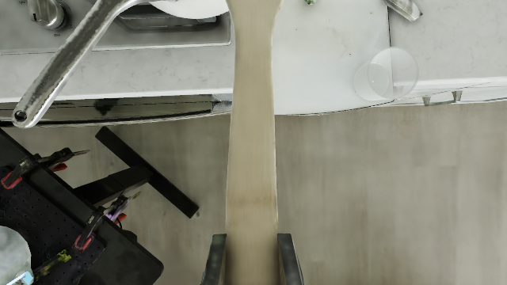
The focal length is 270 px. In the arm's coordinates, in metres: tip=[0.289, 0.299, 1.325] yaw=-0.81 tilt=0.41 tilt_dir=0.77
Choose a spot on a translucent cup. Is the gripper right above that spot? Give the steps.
Translucent cup: pixel (395, 75)
Where the gripper would land: (254, 141)
Offset right in the picture: about 0.214 m
Offset up in the picture: about 0.142 m
Picture right, in the arm's axes = (cos(yaw), sin(yaw)) = (cos(-0.81), sin(-0.81)) = (0.689, -0.724)
Picture up, in the arm's axes = (-sin(yaw), cos(yaw)) = (0.724, 0.689)
Move = offset right * picture right + offset up * picture up = 0.214 * (0.689, -0.724) + 0.142 * (0.724, 0.689) = (0.250, -0.057) m
Target = tip + move = (0.289, 0.299) + (0.250, -0.057) = (0.539, 0.242) m
Length of the move = sqrt(0.250^2 + (-0.057)^2) = 0.256 m
Lined up (within 0.02 m)? 0.256 >= 0.02, so no
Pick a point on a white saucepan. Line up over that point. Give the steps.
White saucepan: pixel (33, 102)
Where the gripper would land: (254, 141)
Offset right in the picture: about -0.215 m
Offset up in the picture: about 0.087 m
Picture right, in the arm's axes = (cos(yaw), sin(yaw)) = (cos(-0.81), sin(-0.81)) = (0.689, -0.724)
Picture up, in the arm's axes = (-sin(yaw), cos(yaw)) = (0.724, 0.689)
Move = offset right * picture right + offset up * picture up = -0.215 * (0.689, -0.724) + 0.087 * (0.724, 0.689) = (-0.085, 0.216) m
Target = tip + move = (0.289, 0.299) + (-0.085, 0.216) = (0.204, 0.515) m
Length of the move = sqrt((-0.085)^2 + 0.216^2) = 0.232 m
Lined up already (within 0.02 m)? 0.232 >= 0.02, so no
